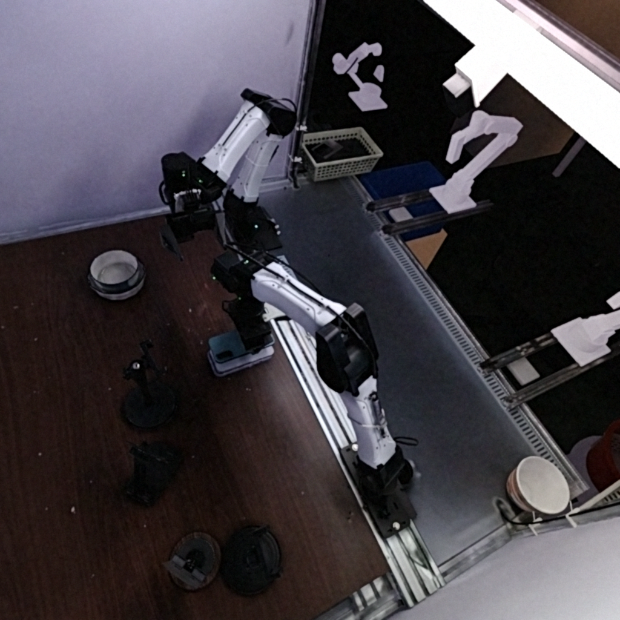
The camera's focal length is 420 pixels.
[request] Could you check which is nearer to the camera, point (222, 148) or the grey phone stand at (202, 554)? Answer in a sentence.
[reply] The closer one is the grey phone stand at (202, 554).
[request] Estimate how far the pale green basket at (346, 132) lies from the grey phone stand at (202, 554) in the physical scene. In inches, please. Roughly is fine. Tell me briefly.
[reply] Roughly 55 inches in a straight line.
[request] Identify whichever of point (307, 157) and the black folding phone stand at (154, 466) lies farther from the camera. Tell me briefly.
[reply] Farther: point (307, 157)
[request] Point (192, 253) or the pale green basket at (346, 132): which one is nearer the camera? Answer in a sentence.
[reply] Point (192, 253) is nearer.
[request] Find out if point (495, 488) is farther than 70 inches from the camera
Answer yes or no.
[reply] no
[request] Say the depth of point (183, 589). In inches, please. Roughly is fine. Tell me briefly.
[reply] Depth: 31 inches.
[request] how far away is point (114, 456) from the camera in this shot
In inches, please. Roughly is fine. Tell me briefly.
[reply] 35 inches, roughly.
